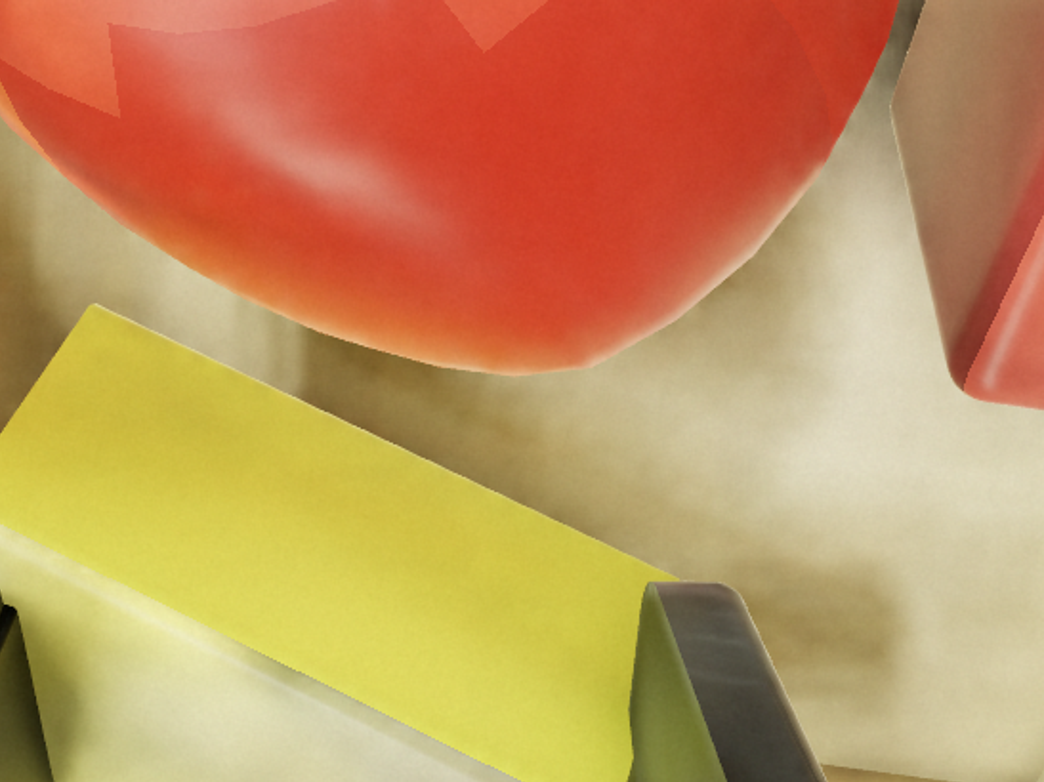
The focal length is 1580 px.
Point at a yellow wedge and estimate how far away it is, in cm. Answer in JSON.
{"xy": [300, 737], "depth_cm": 11.0}
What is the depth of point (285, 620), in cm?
10.9
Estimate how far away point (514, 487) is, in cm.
15.6
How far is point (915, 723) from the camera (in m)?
0.17
